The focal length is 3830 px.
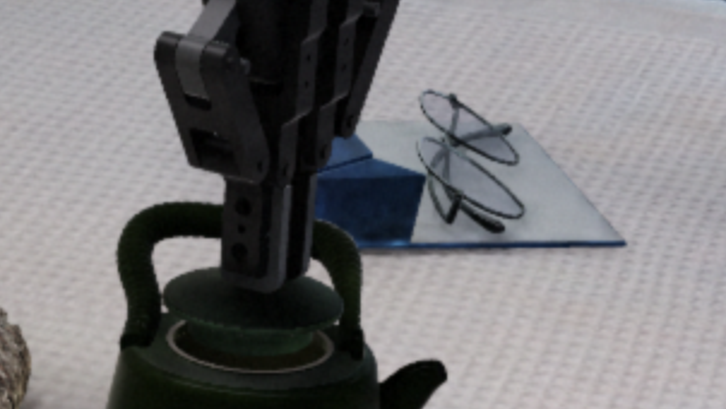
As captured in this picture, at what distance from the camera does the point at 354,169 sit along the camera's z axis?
1.545 meters

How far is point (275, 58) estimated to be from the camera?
1233mm

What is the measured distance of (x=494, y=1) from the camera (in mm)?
1932

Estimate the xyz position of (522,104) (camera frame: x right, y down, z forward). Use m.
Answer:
(0.074, -0.046, 1.768)

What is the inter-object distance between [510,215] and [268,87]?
0.354 meters

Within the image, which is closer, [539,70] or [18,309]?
[18,309]

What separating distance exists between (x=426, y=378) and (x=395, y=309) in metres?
0.207

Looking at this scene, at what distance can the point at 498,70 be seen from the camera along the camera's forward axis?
1816 mm

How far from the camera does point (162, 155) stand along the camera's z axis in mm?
1654

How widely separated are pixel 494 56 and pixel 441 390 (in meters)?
0.443

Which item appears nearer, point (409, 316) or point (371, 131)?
point (409, 316)

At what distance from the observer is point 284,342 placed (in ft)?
4.182

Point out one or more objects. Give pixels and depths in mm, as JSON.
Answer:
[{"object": "eyeglasses", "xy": [455, 128], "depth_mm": 1658}, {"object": "dark green teapot lid", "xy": [251, 313], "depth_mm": 1266}]

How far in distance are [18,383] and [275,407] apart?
10.9 cm

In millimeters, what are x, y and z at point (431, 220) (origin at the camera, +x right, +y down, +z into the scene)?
(28, 6, 1592)

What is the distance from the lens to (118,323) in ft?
4.778

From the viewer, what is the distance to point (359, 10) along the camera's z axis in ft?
4.135

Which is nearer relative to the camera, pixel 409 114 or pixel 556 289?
pixel 556 289
